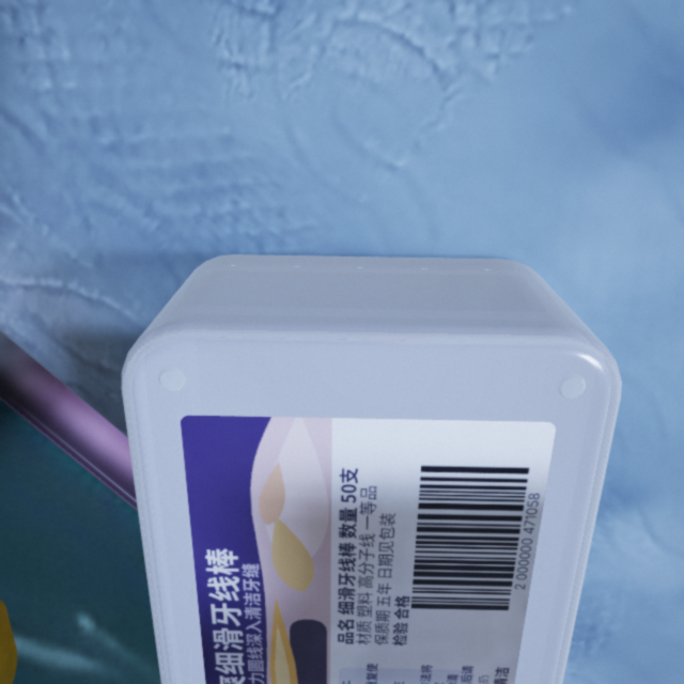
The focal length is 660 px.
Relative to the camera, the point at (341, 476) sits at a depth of 8.2cm.
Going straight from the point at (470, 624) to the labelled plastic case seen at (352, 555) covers 2.0cm.
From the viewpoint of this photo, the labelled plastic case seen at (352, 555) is 8.7cm away.
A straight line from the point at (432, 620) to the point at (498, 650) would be 1.1cm long.
